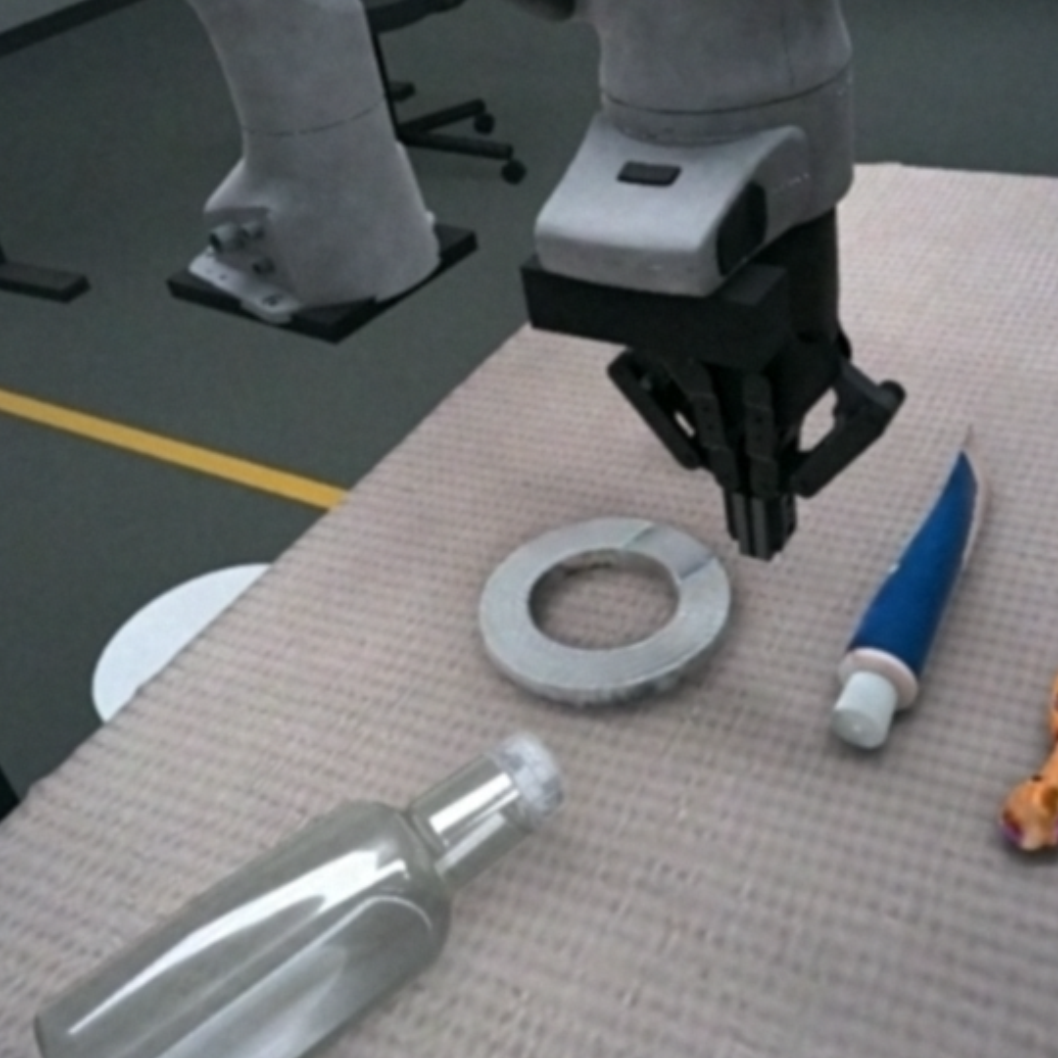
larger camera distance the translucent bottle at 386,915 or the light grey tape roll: the light grey tape roll
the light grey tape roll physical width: 13.0 centimeters
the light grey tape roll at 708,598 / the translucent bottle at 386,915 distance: 23.6 centimeters
